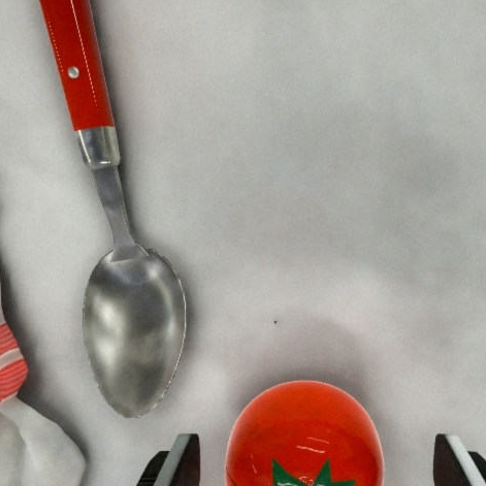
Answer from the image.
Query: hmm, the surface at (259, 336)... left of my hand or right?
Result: left
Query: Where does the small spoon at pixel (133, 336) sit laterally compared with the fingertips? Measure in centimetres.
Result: 7.3 left
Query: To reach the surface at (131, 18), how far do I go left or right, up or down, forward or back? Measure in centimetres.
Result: 7.0 left / 15.6 up / 2.6 forward
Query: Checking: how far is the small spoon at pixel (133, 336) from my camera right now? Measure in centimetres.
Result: 16.6
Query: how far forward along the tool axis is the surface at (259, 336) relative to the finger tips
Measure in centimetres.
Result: 2.3
